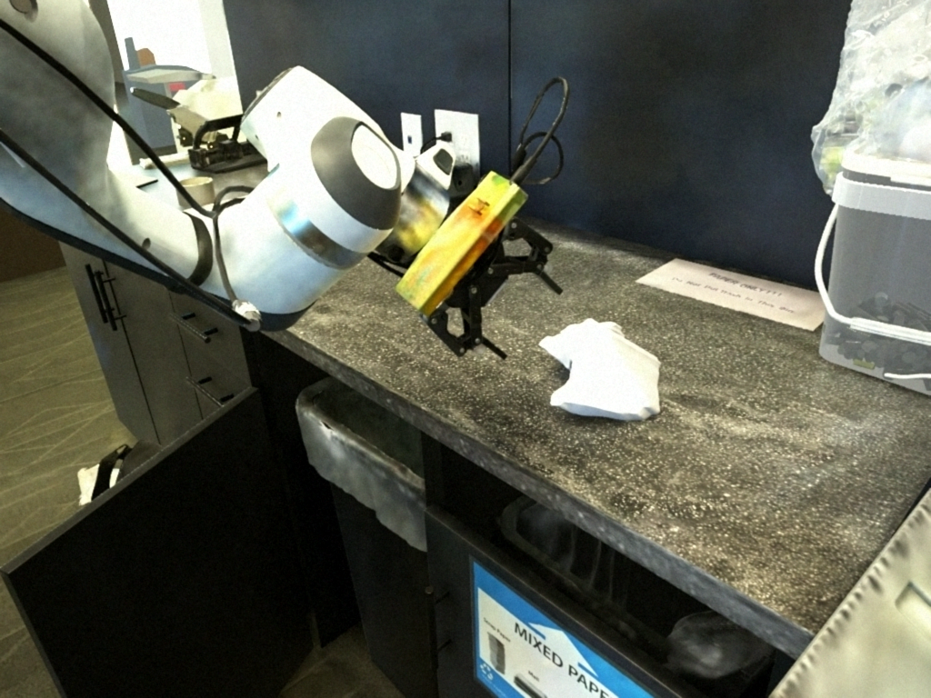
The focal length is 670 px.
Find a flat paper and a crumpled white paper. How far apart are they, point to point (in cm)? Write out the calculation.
Flat paper: pixel (678, 279), depth ≈ 106.3 cm
Crumpled white paper: pixel (625, 380), depth ≈ 73.8 cm
Difference in the image plane ≈ 21.6 cm
Depth difference = 106.3 - 73.8 = 32.5 cm
Total distance = sqrt(difference in the image plane^2 + depth difference^2) = sqrt(21.6^2 + 32.5^2) = 39.0 cm
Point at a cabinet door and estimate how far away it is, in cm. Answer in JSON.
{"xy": [213, 513], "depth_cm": 111.1}
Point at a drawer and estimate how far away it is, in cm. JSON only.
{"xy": [208, 383], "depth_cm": 135.9}
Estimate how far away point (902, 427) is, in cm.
69.8
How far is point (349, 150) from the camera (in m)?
0.487
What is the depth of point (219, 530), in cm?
113.3
